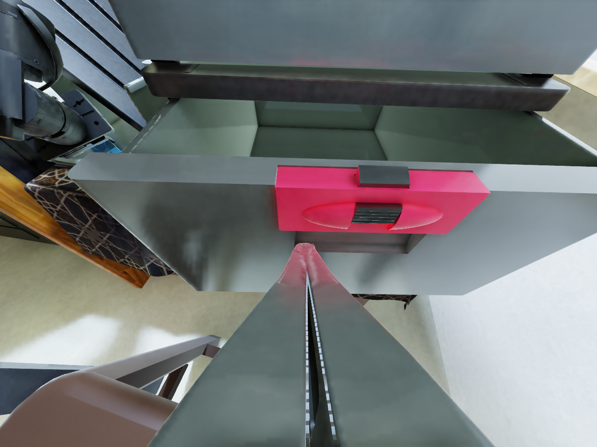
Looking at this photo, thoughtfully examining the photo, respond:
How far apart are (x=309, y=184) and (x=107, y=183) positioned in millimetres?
94

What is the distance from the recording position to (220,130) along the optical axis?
0.229 meters

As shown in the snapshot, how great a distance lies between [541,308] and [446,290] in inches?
11.90

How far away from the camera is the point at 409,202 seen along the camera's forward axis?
9.8 cm

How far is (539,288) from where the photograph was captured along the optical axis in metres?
0.342

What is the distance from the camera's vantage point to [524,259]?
148 millimetres

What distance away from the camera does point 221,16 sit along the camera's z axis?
4.42 inches

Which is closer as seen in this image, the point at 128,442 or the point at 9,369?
the point at 128,442

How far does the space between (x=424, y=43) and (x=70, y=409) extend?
351 mm

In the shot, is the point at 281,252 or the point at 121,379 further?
the point at 121,379

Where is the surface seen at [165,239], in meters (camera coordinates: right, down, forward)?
(-0.087, 0.011, 0.130)

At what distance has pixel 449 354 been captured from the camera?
20.56 inches

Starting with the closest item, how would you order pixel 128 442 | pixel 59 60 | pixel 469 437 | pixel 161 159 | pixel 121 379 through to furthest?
pixel 469 437 < pixel 161 159 < pixel 128 442 < pixel 121 379 < pixel 59 60

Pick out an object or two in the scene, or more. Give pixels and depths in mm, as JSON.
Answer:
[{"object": "pinkish-red rectangular block", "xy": [320, 210], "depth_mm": 100}]

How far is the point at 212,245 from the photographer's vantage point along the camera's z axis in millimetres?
135

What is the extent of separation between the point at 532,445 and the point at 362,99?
1.915 ft

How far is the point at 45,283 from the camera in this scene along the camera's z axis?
0.656 metres

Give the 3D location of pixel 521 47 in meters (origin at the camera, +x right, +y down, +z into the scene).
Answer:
(0.138, -0.109, 0.122)
